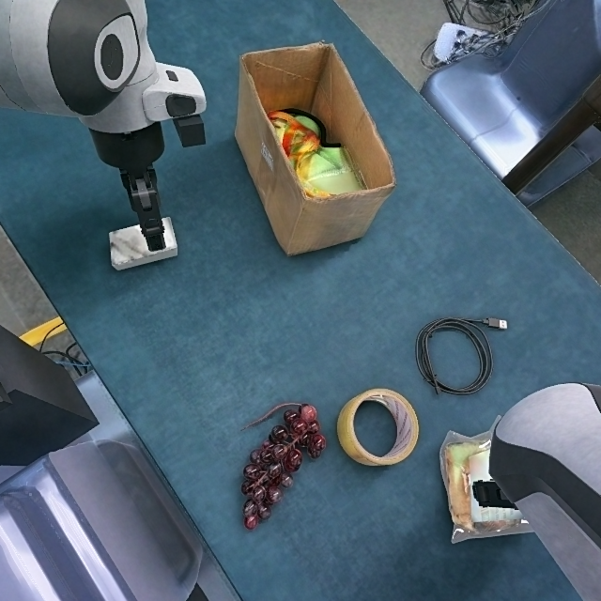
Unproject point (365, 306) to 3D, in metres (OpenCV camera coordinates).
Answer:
(0.096, 0.009, 0.677)

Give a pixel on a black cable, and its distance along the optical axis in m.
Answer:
[426,335], 0.662 m

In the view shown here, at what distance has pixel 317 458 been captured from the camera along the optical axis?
0.590 metres

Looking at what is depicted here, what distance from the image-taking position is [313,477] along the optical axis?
582mm

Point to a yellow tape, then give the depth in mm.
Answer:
(410, 431), 575 mm

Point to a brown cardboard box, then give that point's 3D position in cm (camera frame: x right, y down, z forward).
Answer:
[276,88], at (-3.5, -30.9, 66.9)

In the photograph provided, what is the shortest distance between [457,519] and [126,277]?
0.536m

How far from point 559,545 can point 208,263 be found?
1.707 ft

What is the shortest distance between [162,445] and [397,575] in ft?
1.073

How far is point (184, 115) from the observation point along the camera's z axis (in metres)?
0.487

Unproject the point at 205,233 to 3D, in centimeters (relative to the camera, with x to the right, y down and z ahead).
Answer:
(-14.0, -9.9, 67.5)

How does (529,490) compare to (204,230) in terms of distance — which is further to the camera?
(204,230)

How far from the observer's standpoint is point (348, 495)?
1.907 ft

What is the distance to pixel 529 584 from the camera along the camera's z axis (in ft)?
1.902

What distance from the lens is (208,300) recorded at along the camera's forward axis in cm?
64.0

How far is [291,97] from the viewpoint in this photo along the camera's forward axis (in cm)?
69.7

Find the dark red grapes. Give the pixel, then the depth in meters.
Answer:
(251, 511), 0.534 meters

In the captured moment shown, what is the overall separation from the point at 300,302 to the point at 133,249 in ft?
0.792

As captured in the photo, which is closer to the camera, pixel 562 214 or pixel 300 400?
pixel 300 400

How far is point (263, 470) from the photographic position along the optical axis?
563 millimetres

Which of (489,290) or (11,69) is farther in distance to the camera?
(489,290)
